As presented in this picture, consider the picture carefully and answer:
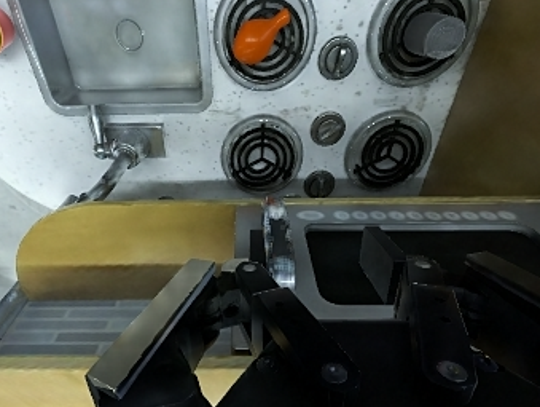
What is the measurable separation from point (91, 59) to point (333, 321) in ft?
1.932

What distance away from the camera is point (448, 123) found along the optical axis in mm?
553

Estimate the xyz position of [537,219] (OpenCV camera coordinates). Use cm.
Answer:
(23.3, 2.1, 31.8)

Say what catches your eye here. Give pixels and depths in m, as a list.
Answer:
- sink [102,40]: 0.523 m
- grey cylinder [426,29]: 0.428 m

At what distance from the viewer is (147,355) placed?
7.3 centimetres

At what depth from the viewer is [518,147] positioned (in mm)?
415

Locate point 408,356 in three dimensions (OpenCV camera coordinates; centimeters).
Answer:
(3.4, 4.0, 8.2)

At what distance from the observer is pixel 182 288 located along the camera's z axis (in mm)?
99

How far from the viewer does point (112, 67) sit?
541 millimetres

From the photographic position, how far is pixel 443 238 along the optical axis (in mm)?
302

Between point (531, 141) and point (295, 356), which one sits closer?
point (295, 356)

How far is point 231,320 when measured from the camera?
12.0 cm

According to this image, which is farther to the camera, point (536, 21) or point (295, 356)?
point (536, 21)

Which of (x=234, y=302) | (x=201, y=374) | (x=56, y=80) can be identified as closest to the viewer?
(x=234, y=302)

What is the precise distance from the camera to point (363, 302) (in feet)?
0.756

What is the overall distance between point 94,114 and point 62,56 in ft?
0.406

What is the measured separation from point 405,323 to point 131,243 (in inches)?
11.95

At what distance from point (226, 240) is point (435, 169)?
0.398 meters
